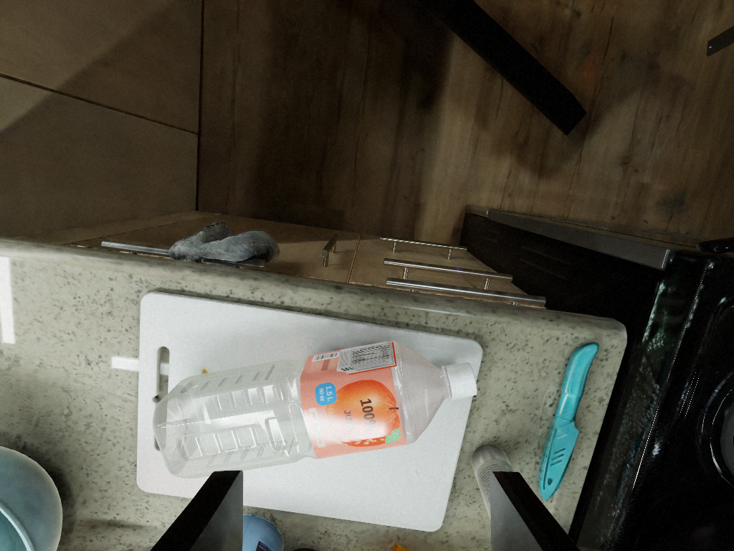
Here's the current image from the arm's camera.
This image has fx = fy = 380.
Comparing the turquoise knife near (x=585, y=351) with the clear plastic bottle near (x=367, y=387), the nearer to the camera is the clear plastic bottle.
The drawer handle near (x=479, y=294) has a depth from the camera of 0.485 meters.
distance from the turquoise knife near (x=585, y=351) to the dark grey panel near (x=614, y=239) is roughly 0.153 meters
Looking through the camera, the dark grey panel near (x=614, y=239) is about 0.460 meters away.
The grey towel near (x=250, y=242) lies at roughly 0.501 meters from the camera.
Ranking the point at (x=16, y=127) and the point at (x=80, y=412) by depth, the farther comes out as the point at (x=16, y=127).
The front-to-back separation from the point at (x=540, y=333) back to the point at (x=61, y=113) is 0.208 meters.
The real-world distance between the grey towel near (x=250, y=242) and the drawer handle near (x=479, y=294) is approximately 0.303 meters.
